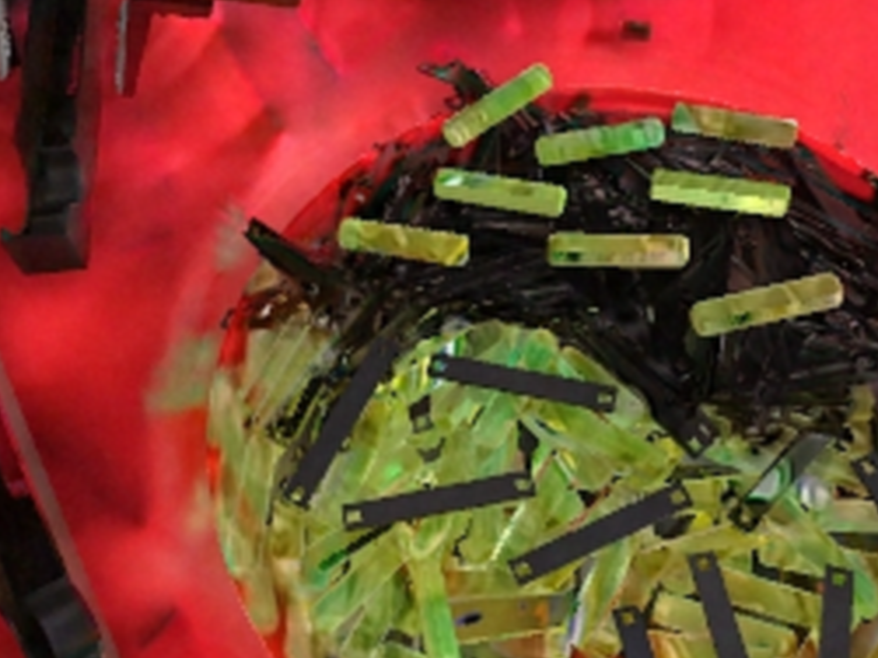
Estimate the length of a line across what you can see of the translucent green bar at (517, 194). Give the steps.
Real size ≈ 3.8 cm
Edges: (434, 181), (563, 202)
Apparent size = √((563 - 434)² + (202 - 181)²) = 131 px
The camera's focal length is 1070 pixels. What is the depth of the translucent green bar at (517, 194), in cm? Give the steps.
Depth = focal length · real size / apparent size = 1070 · 3.8 / 131 = 31.0 cm
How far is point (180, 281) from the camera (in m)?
0.383
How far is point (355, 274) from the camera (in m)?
0.318
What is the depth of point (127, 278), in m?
0.385
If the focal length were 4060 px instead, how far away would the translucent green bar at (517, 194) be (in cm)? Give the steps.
Depth = focal length · real size / apparent size = 4060 · 3.8 / 131 = 117.8 cm
